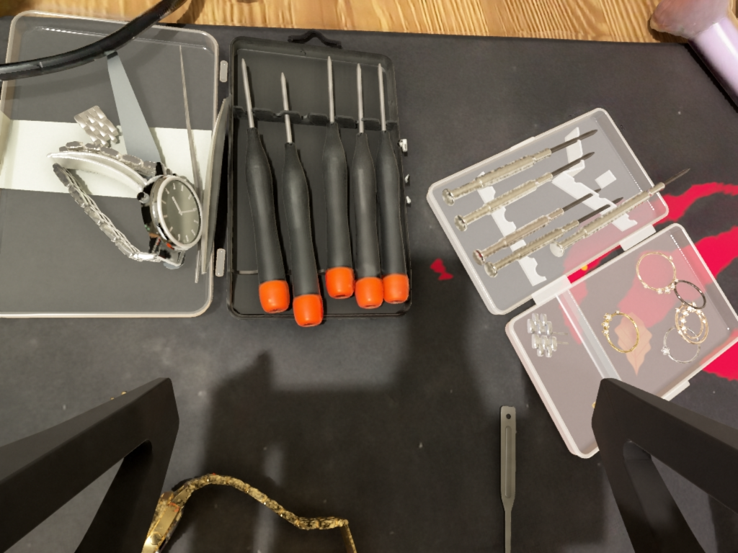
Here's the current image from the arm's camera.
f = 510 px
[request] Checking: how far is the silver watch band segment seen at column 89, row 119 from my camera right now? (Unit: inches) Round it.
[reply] About 8 inches
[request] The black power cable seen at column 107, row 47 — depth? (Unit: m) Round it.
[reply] About 0.20 meters
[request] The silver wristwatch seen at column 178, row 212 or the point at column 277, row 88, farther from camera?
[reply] The point at column 277, row 88
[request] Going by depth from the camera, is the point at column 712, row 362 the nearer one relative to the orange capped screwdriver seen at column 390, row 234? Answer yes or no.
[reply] No
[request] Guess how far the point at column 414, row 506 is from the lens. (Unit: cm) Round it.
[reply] About 20 centimeters
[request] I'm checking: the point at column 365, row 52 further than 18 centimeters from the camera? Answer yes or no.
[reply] Yes
